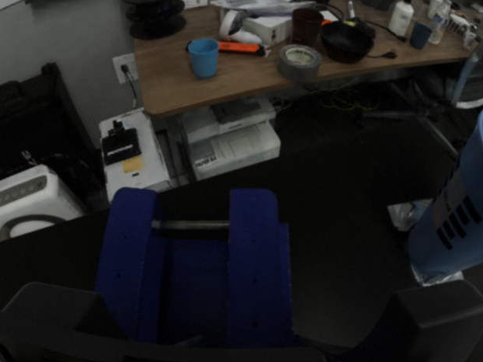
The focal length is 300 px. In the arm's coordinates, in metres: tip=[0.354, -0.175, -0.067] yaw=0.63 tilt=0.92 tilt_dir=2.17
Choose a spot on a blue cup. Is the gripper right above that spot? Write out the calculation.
Blue cup: pixel (463, 227)
Where the gripper would land: (247, 343)
Error right in the picture ≈ 0.134 m
Error up in the picture ≈ 0.050 m
Picture right, in the arm's axes = (cos(yaw), sin(yaw)) = (cos(0.63), sin(0.63)) = (0.808, 0.589)
Picture up, in the arm's axes = (-sin(yaw), cos(yaw)) = (-0.589, 0.808)
Move = error right × picture right + error up × picture up = 0.134 × (0.808, 0.589) + 0.050 × (-0.589, 0.808) = (0.079, 0.119) m
Target = tip + move = (0.354, -0.175) + (0.079, 0.119) = (0.433, -0.056) m
Distance to move = √(0.079² + 0.119²) = 0.143 m
Lined up (within 0.02 m)? 0.143 ≥ 0.02, so no
